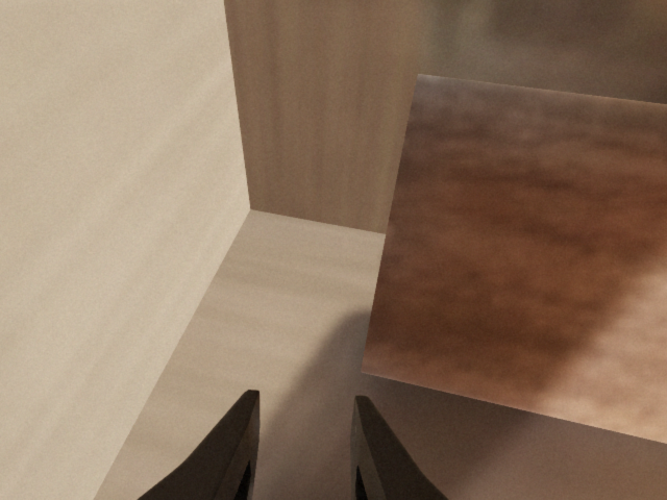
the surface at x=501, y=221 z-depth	113 millimeters
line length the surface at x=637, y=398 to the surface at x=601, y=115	74 millimeters
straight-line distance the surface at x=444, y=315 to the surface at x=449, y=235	21 millimeters
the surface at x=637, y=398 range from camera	121 millimeters
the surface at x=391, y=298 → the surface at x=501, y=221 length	33 millimeters
